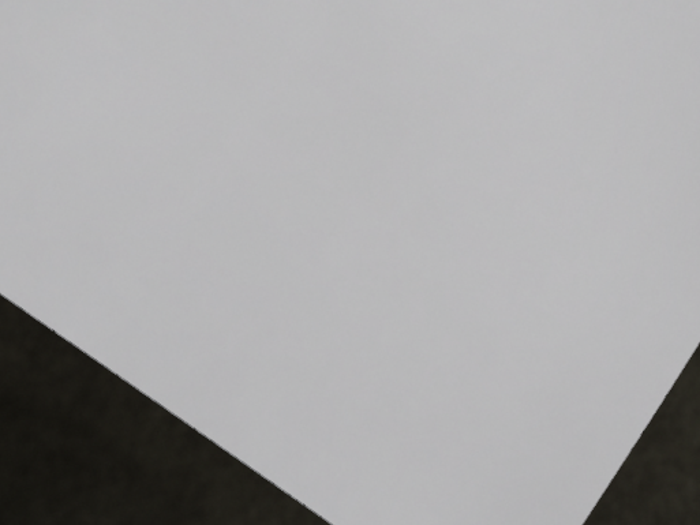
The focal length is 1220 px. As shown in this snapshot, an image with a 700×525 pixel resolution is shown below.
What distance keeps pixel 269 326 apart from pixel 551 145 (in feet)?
0.32

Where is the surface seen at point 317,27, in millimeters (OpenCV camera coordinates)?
(-10, -69, 355)

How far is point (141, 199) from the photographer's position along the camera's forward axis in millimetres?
344

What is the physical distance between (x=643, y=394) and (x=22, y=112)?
194mm

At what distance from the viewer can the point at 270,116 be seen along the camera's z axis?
35.1 centimetres

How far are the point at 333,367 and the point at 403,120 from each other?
7.4 centimetres

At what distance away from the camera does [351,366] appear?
34.4 centimetres

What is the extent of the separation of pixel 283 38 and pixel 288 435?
0.376ft

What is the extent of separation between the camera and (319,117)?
352mm

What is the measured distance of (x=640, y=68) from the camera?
0.36 metres

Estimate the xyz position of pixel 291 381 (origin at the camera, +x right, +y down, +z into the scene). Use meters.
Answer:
(-0.017, 0.033, 0.341)

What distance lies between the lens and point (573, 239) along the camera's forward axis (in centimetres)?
35.4

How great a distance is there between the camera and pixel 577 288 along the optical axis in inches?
13.88

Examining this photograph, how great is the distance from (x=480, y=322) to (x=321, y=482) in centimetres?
6.3

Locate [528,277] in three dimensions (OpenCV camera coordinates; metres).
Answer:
(0.050, 0.004, 0.352)

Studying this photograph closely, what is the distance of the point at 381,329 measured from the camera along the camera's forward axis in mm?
346

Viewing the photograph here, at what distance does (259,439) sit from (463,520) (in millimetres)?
60

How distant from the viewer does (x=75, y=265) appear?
34.0cm
